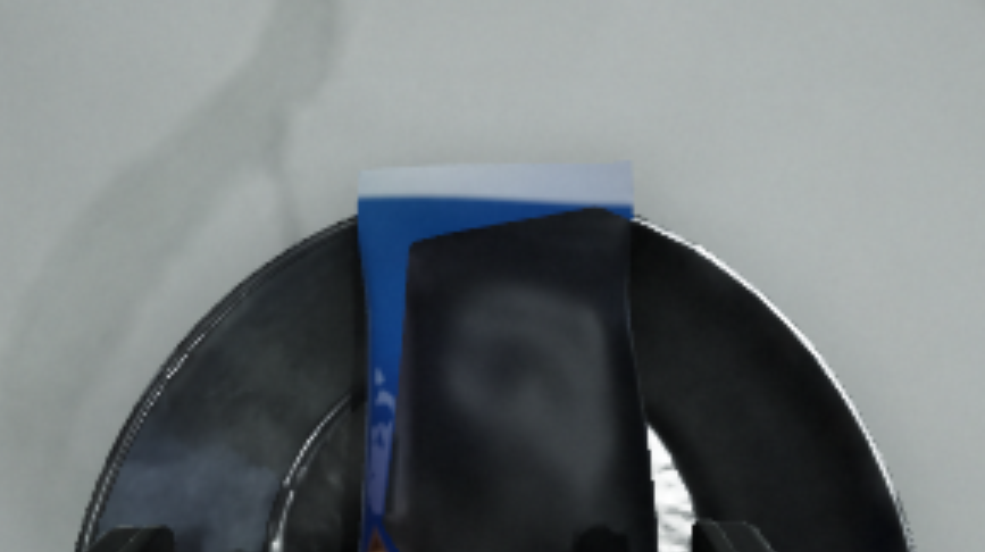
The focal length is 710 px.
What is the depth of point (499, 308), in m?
0.11
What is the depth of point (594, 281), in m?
0.12
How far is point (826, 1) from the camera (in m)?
0.17
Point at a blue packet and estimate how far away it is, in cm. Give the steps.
Position in the image: (533, 311)
Endpoints: (365, 436), (646, 436)
Span in pixels = 646 − 365 = 281 px
True span ≈ 4.3 cm
Distance = focal length × true span ÷ span in pixels = 710 × 4.3 ÷ 281 = 10.9 cm
